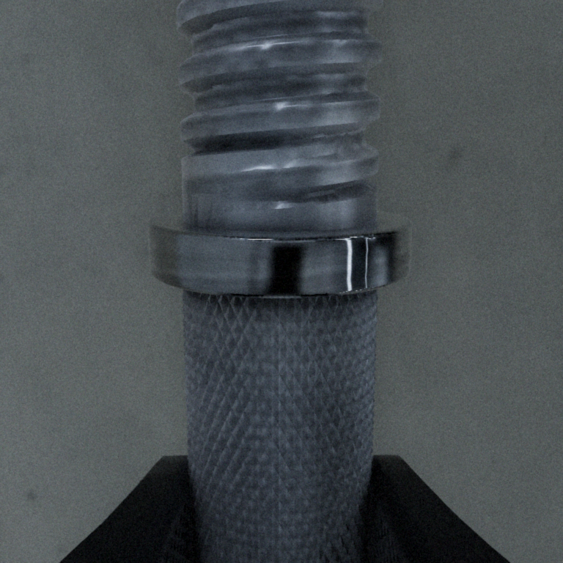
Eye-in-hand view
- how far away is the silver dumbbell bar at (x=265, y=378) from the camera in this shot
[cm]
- Maybe 7.6 cm.
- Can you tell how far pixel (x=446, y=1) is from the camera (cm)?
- It's about 15.9 cm away.
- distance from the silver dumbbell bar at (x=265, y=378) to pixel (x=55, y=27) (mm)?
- Close to 117 mm.
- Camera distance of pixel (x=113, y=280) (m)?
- 0.164 m from the camera.
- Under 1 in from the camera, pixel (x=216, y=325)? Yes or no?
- no
